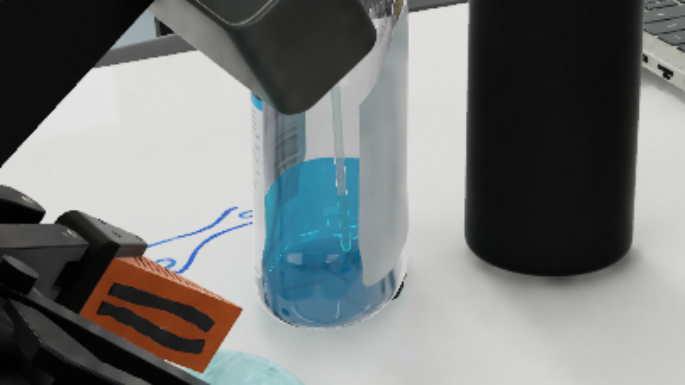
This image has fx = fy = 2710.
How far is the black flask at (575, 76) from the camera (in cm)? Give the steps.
Physical size ≈ 7.5 cm
Edge pixels: (468, 74), (640, 78)
Size in the image = √((640 − 468)² + (78 − 74)²) = 172 px
Depth = focal length × physical size / size in the image = 2710 × 7.5 / 172 = 118.2 cm
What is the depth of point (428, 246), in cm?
123.7
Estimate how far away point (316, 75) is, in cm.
66.4
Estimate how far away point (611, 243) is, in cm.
121.0
